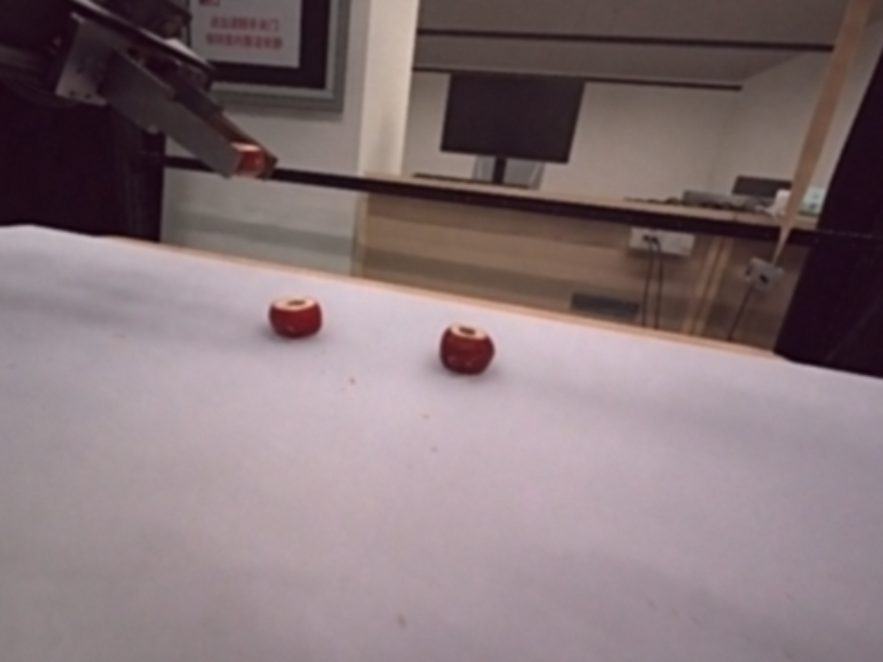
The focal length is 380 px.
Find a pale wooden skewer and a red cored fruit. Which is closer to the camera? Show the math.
Pale wooden skewer: at (807, 167), depth ≈ 7.0 cm
Red cored fruit: at (472, 356), depth ≈ 19.8 cm
Compare the depths: 7.0 < 19.8
Answer: pale wooden skewer
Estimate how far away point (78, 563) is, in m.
0.091
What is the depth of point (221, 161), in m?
0.198
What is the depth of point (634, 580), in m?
0.103
